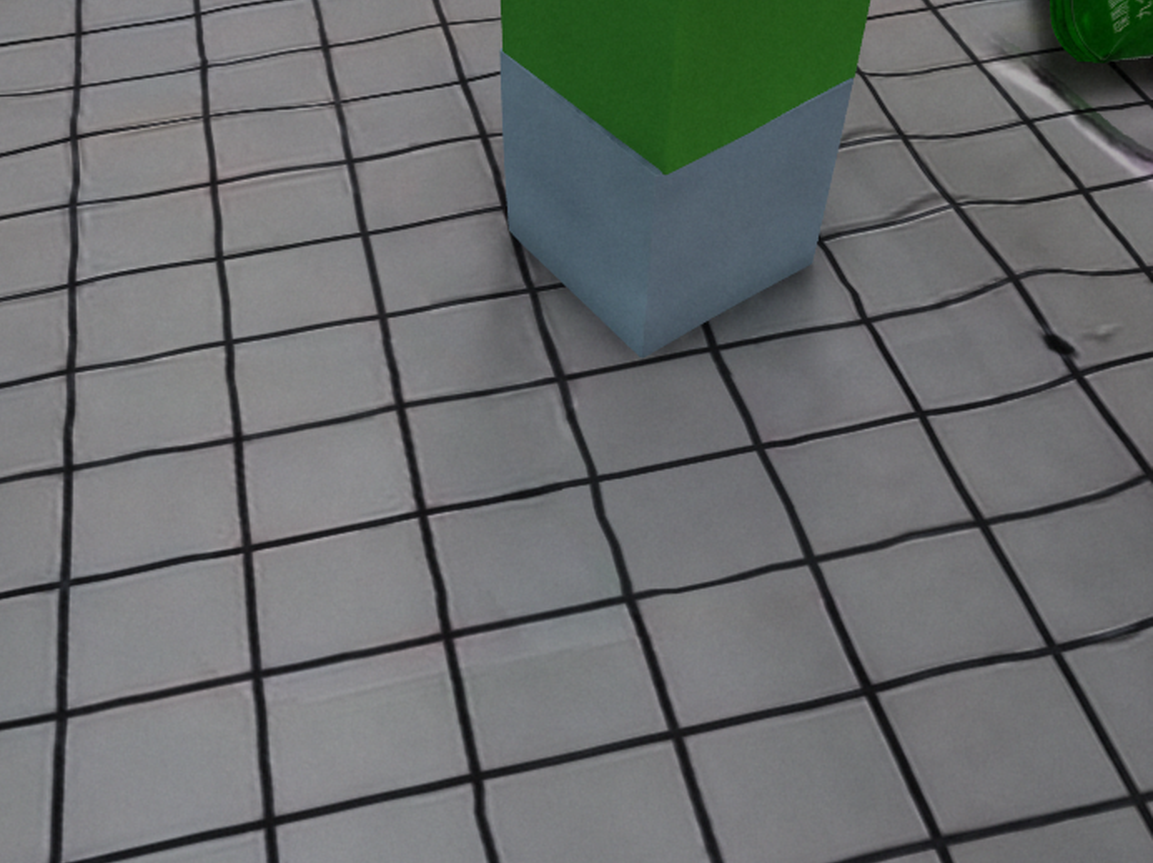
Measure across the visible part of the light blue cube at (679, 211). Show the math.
True span ≈ 9.8 cm
Edges: (505, 197), (821, 224)
Span in the image = √((821 - 505)² + (224 - 197)²) = 317 px
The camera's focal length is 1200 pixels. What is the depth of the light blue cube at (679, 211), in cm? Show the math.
Depth = focal length × true span / span in the image = 1200 × 9.8 / 317 = 37.1 cm
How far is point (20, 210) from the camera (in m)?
0.407
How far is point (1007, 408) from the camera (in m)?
0.341
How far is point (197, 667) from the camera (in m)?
0.296
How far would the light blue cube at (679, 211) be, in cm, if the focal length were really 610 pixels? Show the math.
Depth = focal length × true span / span in the image = 610 × 9.8 / 317 = 18.9 cm
